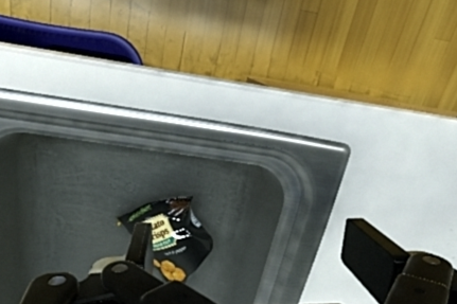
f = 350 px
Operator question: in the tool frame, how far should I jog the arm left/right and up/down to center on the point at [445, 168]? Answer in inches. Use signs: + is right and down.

11.0, 1.3

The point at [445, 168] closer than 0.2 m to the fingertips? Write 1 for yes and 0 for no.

0

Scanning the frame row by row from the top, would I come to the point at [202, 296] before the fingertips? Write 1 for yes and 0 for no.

0

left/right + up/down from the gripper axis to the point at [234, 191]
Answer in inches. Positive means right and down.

2.3, 3.9

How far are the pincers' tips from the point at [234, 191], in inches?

14.9

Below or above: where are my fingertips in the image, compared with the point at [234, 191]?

below

